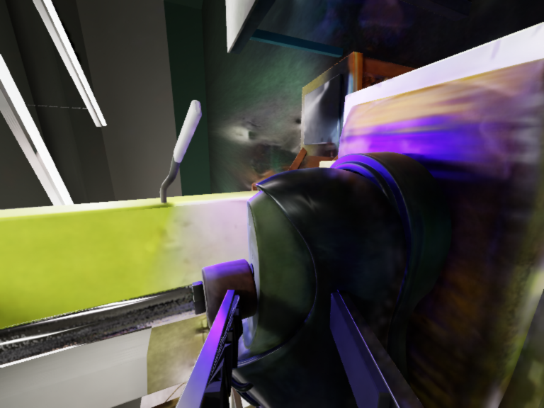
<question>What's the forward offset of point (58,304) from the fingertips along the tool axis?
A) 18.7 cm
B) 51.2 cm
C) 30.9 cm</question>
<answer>A)</answer>
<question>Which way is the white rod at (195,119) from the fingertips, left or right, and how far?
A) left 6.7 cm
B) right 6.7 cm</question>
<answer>A)</answer>
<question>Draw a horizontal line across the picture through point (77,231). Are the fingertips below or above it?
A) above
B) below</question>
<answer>B)</answer>
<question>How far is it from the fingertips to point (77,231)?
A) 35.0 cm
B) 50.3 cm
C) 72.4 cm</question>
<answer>A)</answer>
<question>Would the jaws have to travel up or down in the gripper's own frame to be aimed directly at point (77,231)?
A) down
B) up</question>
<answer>A)</answer>
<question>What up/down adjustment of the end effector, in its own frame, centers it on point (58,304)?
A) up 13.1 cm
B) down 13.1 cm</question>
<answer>B)</answer>
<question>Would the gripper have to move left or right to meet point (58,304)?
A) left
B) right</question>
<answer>A)</answer>
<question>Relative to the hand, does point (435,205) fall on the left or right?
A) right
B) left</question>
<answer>A)</answer>
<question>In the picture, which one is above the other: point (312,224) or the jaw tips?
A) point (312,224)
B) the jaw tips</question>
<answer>A)</answer>
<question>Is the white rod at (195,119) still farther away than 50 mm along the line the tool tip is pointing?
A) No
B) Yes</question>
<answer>B)</answer>
